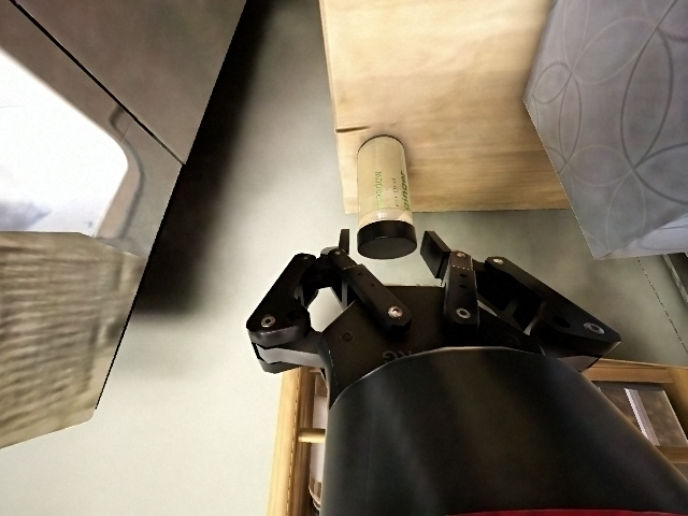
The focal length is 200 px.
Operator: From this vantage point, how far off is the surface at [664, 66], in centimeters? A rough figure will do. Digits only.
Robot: 6
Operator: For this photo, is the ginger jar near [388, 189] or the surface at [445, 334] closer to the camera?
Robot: surface at [445, 334]
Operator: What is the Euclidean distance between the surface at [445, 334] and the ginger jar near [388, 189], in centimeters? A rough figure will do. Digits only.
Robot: 12
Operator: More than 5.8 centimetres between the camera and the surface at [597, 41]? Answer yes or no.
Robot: Yes.
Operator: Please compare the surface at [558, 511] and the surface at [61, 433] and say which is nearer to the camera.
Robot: surface at [558, 511]
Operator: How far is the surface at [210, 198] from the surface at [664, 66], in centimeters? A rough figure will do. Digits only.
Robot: 44
